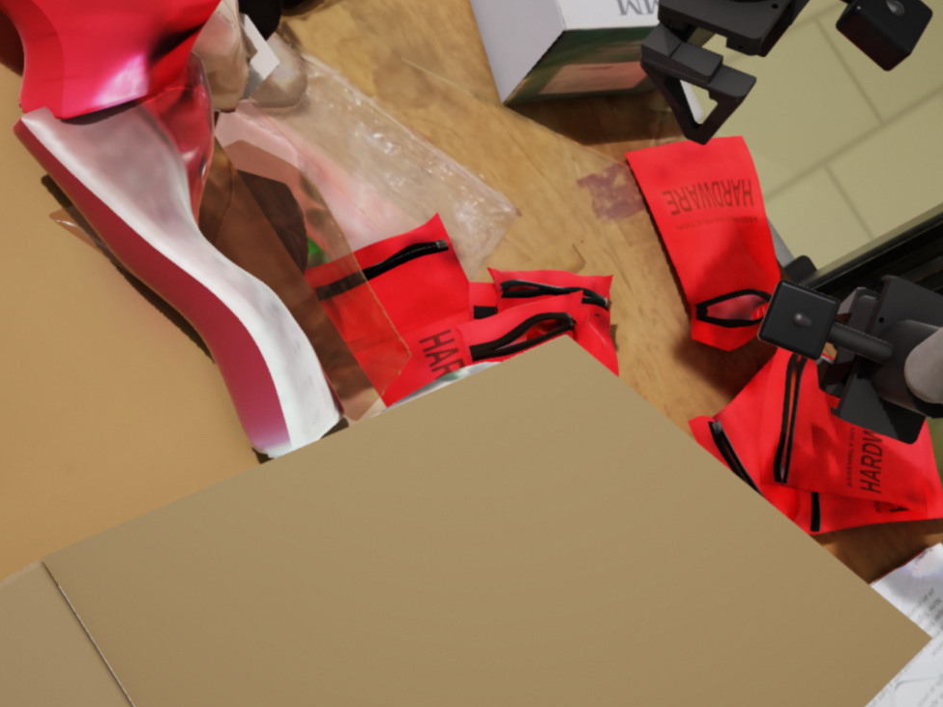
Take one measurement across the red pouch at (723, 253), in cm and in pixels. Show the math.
Real size ≈ 18.8 cm
Opposite edges: (683, 141), (754, 337)
Apparent size = √((754 - 683)² + (337 - 141)²) = 208 px
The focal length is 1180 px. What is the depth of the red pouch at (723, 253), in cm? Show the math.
Depth = focal length · real size / apparent size = 1180 · 18.8 / 208 = 106.7 cm
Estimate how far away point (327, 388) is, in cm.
65.8
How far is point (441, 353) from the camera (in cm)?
86.0
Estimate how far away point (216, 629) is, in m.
0.374
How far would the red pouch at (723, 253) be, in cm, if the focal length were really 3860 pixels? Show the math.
Depth = focal length · real size / apparent size = 3860 · 18.8 / 208 = 348.9 cm
